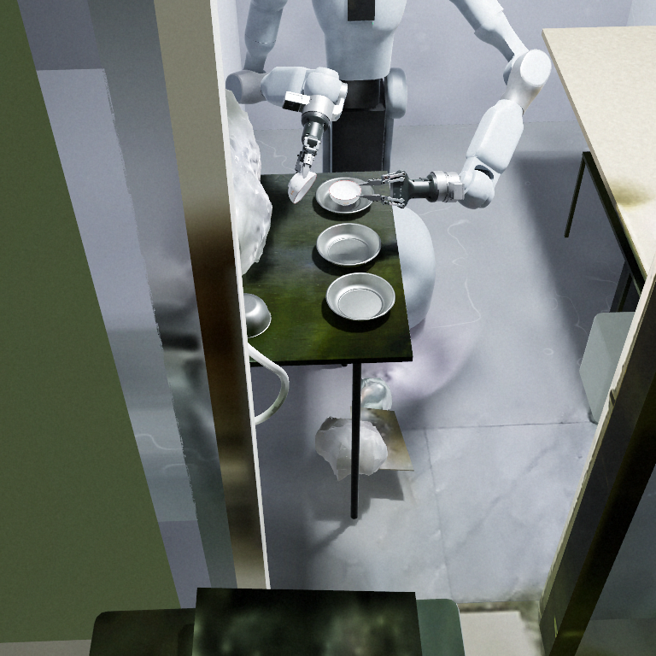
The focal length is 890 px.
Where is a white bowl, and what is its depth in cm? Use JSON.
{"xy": [350, 189], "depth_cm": 244.9}
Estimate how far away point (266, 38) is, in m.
2.381
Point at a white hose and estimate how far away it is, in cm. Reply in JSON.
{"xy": [273, 369], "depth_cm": 179.8}
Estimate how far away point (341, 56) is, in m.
2.381
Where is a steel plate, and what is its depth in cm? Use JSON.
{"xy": [362, 299], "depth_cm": 216.8}
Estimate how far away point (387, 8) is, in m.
2.280
